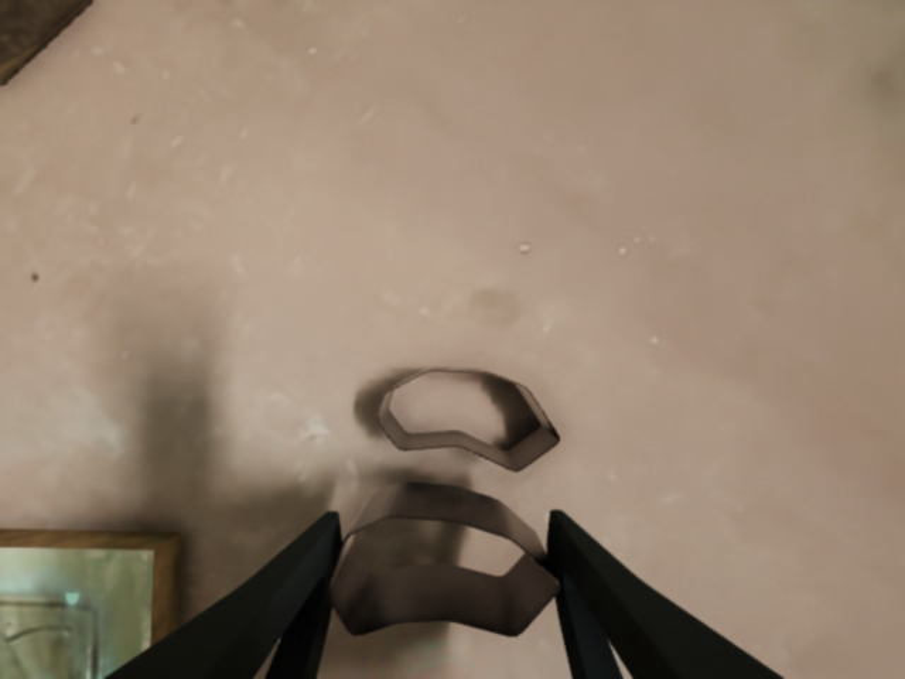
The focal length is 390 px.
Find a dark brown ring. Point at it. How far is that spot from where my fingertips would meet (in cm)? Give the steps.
Where the fingertips would meet: at (444, 529), depth ≈ 10.5 cm
Dark brown ring: at (440, 586), depth ≈ 10.5 cm
Forward = object depth - fingertip depth = 10.5 - 10.5 = 0.0 cm
Right of the fingertips ≈ -0.1 cm
Down from the fingertips ≈ 1.5 cm
Distance = √(forward² + right² + down²) = √(0.0² + (-0.1)² + 1.5²) = 1.5 cm
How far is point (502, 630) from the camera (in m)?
0.093
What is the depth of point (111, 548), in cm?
13.0
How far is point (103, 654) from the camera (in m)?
0.129
